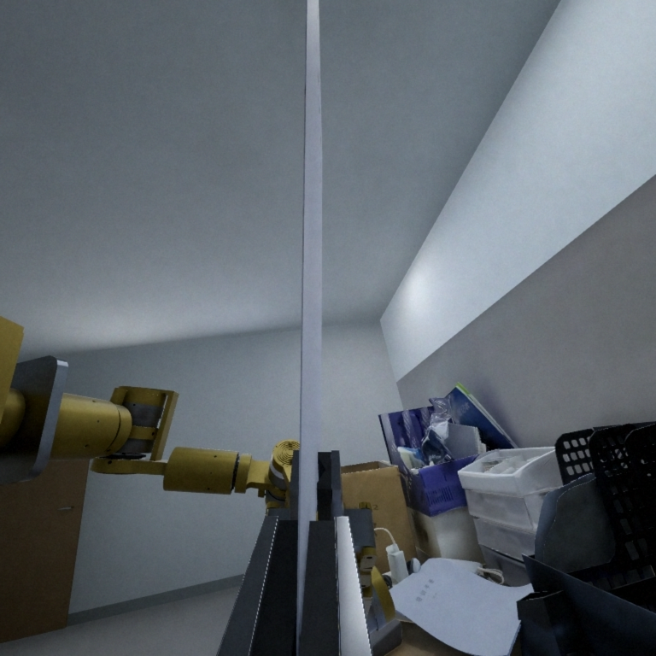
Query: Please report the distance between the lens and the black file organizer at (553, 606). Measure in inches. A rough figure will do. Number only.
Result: 17
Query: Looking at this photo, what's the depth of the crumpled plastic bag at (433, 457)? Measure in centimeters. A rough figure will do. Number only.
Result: 93
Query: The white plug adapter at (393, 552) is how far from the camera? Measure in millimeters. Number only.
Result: 748
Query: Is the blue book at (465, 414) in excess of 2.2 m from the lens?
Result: no
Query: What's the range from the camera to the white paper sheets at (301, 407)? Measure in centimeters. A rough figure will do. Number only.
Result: 6
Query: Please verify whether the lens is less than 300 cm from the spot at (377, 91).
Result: yes
